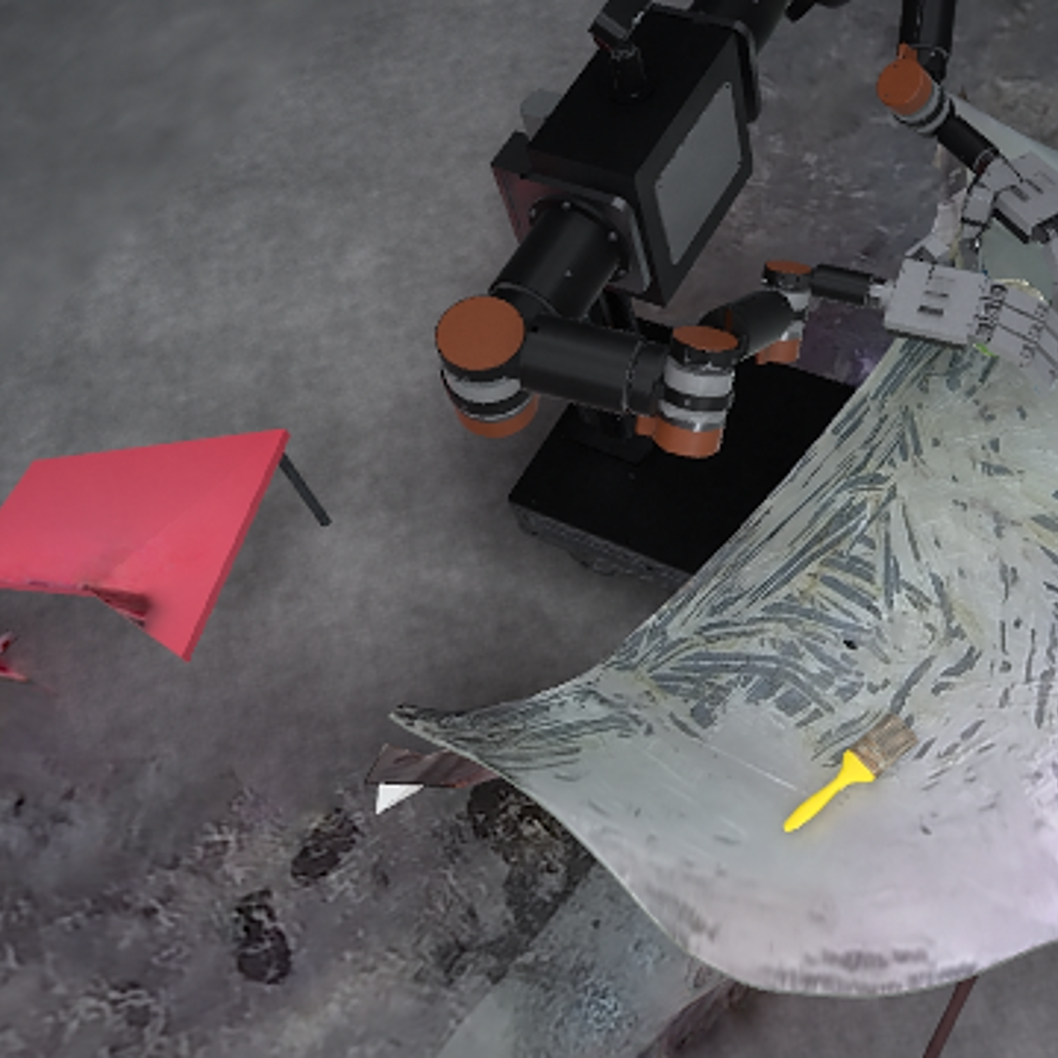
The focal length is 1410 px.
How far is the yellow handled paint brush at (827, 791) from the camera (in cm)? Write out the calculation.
Actual size ≈ 20.6 cm
Endpoints: (784, 828), (905, 726)
Size in pixels = √((905 − 784)² + (828 − 726)²) = 158 px
Distance = focal length × actual size / size in pixels = 1410 × 20.6 / 158 = 183.8 cm
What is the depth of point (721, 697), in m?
1.91
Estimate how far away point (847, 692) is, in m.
1.87
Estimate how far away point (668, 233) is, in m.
2.07
